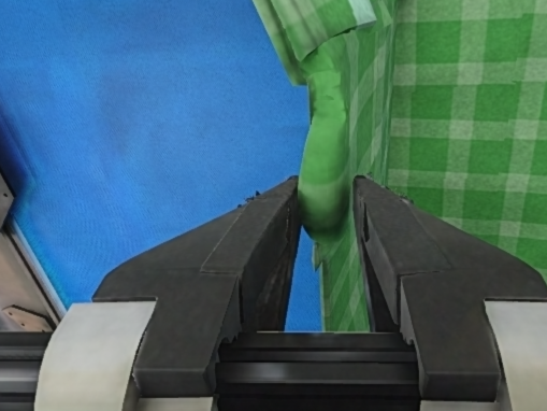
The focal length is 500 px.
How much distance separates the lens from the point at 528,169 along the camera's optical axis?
12.41 inches

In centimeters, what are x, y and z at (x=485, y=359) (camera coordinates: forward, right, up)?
(7.0, 3.0, -2.2)

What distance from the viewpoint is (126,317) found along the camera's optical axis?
8.3 cm

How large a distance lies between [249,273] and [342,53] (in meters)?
0.096

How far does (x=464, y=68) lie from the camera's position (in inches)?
11.34

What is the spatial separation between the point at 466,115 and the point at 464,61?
0.119ft

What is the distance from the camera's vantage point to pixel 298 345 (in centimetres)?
8.7

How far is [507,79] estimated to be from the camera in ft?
0.936

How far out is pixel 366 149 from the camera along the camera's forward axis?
0.736 ft

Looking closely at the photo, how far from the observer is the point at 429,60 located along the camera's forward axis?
0.954 feet

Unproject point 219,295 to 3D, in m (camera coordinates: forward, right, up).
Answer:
(0.085, -0.008, -0.015)

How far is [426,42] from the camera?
11.22 inches

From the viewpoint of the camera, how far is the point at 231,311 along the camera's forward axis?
85 mm

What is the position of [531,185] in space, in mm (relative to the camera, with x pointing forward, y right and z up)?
(321, 174, 13)

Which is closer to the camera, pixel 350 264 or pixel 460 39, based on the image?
pixel 350 264

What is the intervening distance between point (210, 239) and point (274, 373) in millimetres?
33

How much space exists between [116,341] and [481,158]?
0.974ft

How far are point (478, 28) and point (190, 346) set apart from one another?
26.5 cm
